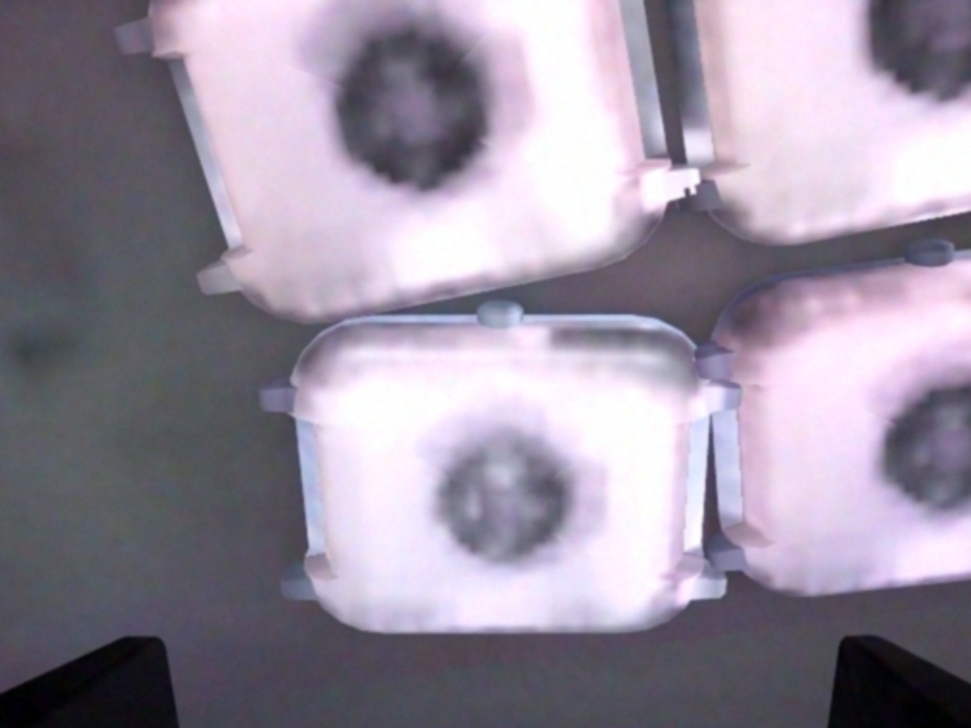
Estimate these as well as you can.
- how far is the spot at (x=45, y=441) away from the gripper tips
Roughly is fine.
- My estimate: 3 inches.
- The spot at (x=653, y=585): how far in front of the fingers, along the direction the hand points? Roughly is fine.
- About 1 inch.
- In this wrist-cam shot, is the spot at (x=653, y=585) right of the fingers? Write 1 for yes and 0 for no.
- 1
